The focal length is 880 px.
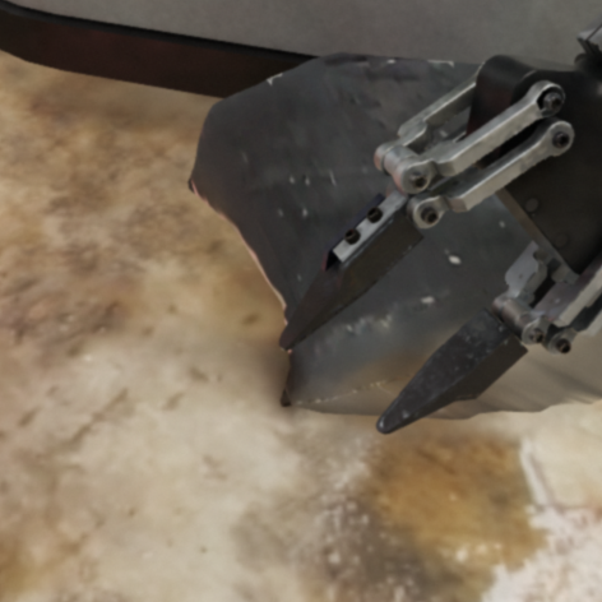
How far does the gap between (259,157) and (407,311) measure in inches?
4.30

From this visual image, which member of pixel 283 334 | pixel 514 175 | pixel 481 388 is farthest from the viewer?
pixel 481 388

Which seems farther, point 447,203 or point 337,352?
point 337,352

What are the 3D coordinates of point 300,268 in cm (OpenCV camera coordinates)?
(0.0, -1.7, 46.4)

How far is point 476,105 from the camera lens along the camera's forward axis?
0.290 meters

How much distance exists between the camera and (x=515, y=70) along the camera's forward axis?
272mm

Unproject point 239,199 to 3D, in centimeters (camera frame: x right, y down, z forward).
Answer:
(-3.3, -5.4, 46.8)

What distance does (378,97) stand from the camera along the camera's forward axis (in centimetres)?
42.6

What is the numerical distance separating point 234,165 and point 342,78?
74 millimetres

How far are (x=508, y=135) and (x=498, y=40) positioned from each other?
274 mm

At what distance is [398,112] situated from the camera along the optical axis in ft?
1.396

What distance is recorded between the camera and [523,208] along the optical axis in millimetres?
289

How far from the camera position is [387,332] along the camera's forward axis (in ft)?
1.502

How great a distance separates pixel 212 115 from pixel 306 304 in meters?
0.190

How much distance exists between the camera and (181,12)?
0.556 m

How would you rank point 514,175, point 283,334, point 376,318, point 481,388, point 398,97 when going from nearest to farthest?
point 514,175, point 283,334, point 481,388, point 398,97, point 376,318

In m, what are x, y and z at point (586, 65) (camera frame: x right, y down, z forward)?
(0.092, -0.076, 0.286)

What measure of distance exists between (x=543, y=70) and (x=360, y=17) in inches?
10.96

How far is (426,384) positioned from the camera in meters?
0.326

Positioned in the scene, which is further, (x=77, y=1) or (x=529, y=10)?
(x=77, y=1)

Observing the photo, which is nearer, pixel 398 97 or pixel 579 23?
pixel 398 97

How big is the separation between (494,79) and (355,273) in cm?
7.5

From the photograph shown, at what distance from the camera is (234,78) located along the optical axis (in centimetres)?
58.3
